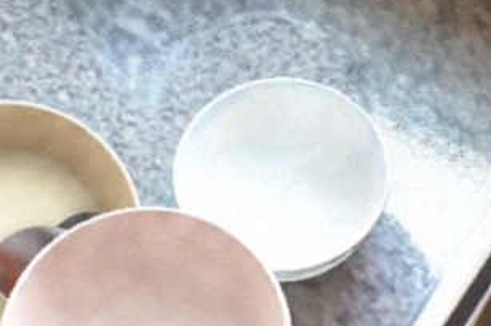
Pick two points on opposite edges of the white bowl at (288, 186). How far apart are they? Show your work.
Real span: about 11.6 cm
Opposite edges: (203, 108), (370, 231)
Span in the image = sqrt((370 - 203)^2 + (231 - 108)^2) = 207 px
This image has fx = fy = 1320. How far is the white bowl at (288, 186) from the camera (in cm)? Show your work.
Depth = focal length * real span / span in the image = 1320 * 11.6 / 207 = 74.0 cm
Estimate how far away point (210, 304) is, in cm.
56.9
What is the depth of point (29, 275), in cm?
53.5
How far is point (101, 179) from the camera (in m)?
0.75
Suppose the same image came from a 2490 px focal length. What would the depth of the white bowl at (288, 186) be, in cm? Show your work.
Depth = focal length * real span / span in the image = 2490 * 11.6 / 207 = 139.5 cm
